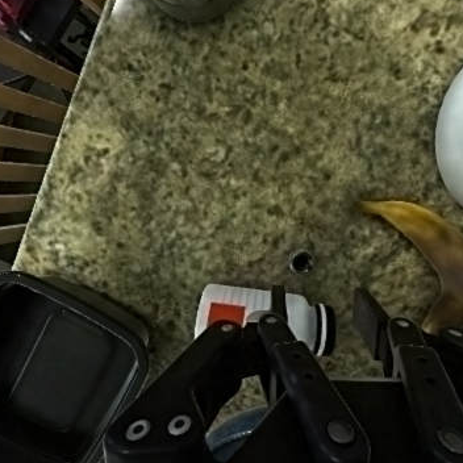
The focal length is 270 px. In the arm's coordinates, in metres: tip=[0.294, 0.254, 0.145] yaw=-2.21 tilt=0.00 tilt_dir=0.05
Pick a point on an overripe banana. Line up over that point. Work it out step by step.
Overripe banana: pixel (442, 247)
Spot straight below the gripper: (303, 260)
Error right in the picture ≈ 0.100 m
Error up in the picture ≈ 0.021 m
Picture right, in the arm's axes = (cos(yaw), sin(yaw)) = (cos(-2.21), sin(-2.21)) = (-0.597, -0.803)
Picture up, in the arm's axes = (-sin(yaw), cos(yaw)) = (0.803, -0.597)
Move = error right * picture right + error up * picture up = 0.100 * (-0.597, -0.803) + 0.021 * (0.803, -0.597) = (-0.043, -0.093) m
Target = tip + move = (0.294, 0.254) + (-0.043, -0.093) = (0.251, 0.161) m
Length of the move = sqrt((-0.043)^2 + (-0.093)^2) = 0.102 m
Lined up to begin with (within 0.02 m)? 0.102 >= 0.02, so no
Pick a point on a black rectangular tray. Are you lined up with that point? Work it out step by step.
Black rectangular tray: pixel (45, 411)
Spot straight below the gripper: (303, 260)
Error right in the picture ≈ -0.248 m
Error up in the picture ≈ -0.161 m
Picture right, in the arm's axes = (cos(yaw), sin(yaw)) = (cos(-2.21), sin(-2.21)) = (-0.597, -0.803)
Picture up, in the arm's axes = (-sin(yaw), cos(yaw)) = (0.803, -0.597)
Move = error right * picture right + error up * picture up = -0.248 * (-0.597, -0.803) + (-0.161) * (0.803, -0.597) = (0.019, 0.295) m
Target = tip + move = (0.294, 0.254) + (0.019, 0.295) = (0.313, 0.549) m
Length of the move = sqrt(0.019^2 + 0.295^2) = 0.296 m
Lined up (within 0.02 m)? 0.296 >= 0.02, so no
